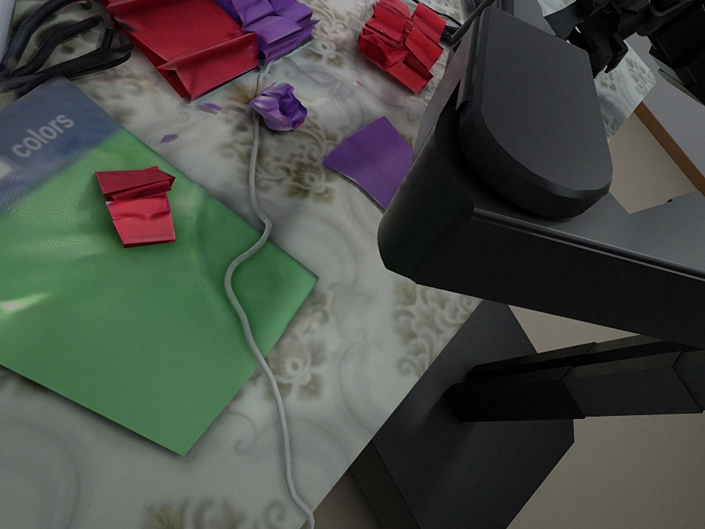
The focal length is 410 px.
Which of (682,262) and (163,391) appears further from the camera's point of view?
(163,391)

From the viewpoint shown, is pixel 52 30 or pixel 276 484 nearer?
pixel 276 484

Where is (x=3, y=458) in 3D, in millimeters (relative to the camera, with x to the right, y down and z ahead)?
(-245, 136, 285)

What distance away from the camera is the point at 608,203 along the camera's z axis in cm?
22.5

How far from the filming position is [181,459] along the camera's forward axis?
330 mm

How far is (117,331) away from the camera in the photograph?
0.33 metres

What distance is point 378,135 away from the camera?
54.5 cm

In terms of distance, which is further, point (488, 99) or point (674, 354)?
point (674, 354)

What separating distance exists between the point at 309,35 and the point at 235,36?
120 mm

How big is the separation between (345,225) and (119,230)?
0.767ft

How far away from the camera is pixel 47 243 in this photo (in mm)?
326

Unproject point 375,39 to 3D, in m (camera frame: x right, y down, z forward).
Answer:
(0.031, -0.305, 0.560)

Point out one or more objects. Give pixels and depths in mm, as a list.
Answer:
- light grey cable (287, 473): 353 mm
- crumpled purple paper (272, 106): 449 mm

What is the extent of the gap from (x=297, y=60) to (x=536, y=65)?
374mm

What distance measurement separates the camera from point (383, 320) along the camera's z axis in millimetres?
457

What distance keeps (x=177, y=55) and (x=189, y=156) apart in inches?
4.31

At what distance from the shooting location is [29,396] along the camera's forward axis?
11.92 inches

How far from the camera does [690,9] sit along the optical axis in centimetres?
60.8
